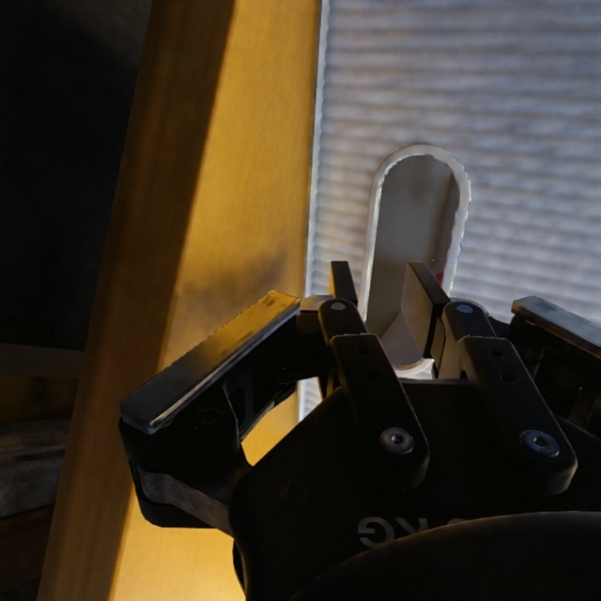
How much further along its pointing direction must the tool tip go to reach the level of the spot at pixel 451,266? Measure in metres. Looks like 0.008 m.
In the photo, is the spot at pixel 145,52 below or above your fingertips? In the photo, the spot at pixel 145,52 is above the fingertips.
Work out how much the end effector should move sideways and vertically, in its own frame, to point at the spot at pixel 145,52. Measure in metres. Move the gripper 0.083 m left and 0.083 m up.
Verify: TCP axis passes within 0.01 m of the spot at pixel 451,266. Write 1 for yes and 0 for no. 0
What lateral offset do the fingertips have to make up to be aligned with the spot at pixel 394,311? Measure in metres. 0.064 m right.
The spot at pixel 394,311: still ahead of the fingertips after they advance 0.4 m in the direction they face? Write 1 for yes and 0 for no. 0
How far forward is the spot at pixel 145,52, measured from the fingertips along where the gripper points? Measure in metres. About 0.006 m, forward only.
